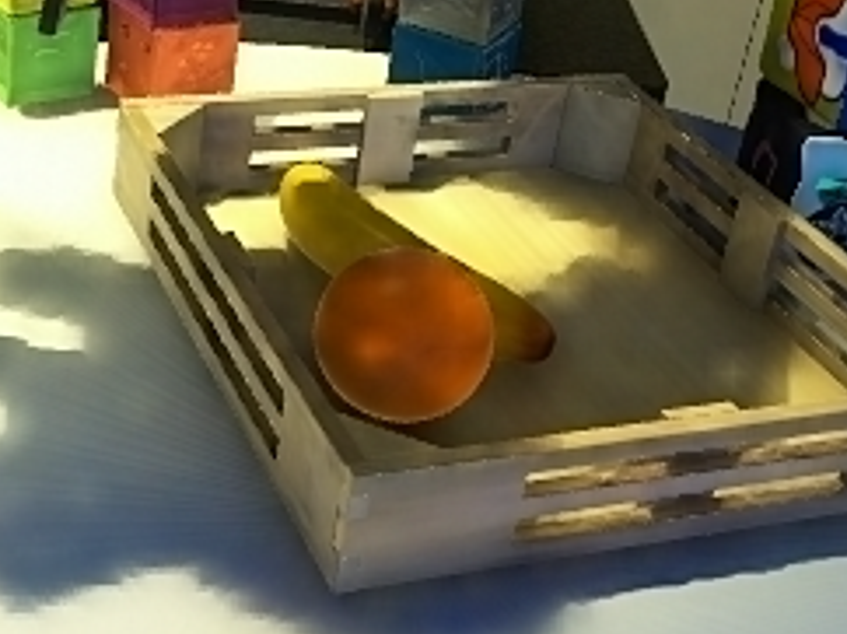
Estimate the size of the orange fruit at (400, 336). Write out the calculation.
Real size ≈ 6.8 cm
Endpoints: (315, 336), (492, 336)
Size in the image = 492 - 315 = 177 px
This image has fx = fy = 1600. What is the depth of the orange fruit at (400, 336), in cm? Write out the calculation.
Depth = focal length × real size / size in the image = 1600 × 6.8 / 177 = 61.5 cm
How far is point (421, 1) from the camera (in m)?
0.883
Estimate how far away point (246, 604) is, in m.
0.550
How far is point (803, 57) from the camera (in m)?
0.759
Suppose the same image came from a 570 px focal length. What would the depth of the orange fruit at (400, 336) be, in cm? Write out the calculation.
Depth = focal length × real size / size in the image = 570 × 6.8 / 177 = 21.9 cm
